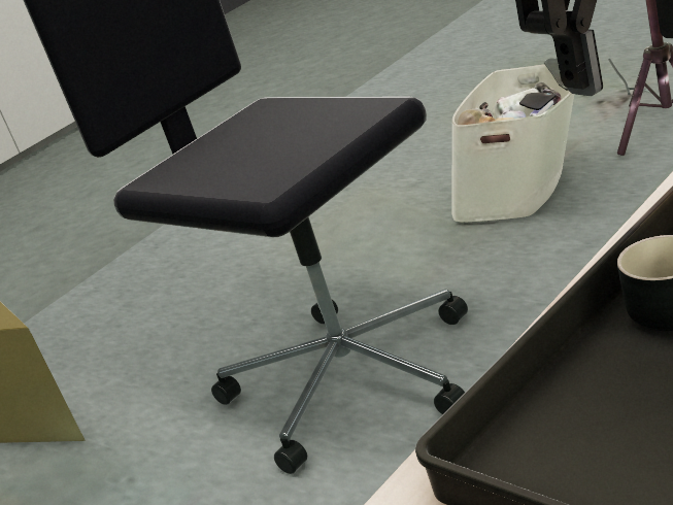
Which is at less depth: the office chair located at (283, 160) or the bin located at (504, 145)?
the office chair
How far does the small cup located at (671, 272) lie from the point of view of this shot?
0.7 m
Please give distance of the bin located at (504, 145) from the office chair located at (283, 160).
0.7 m
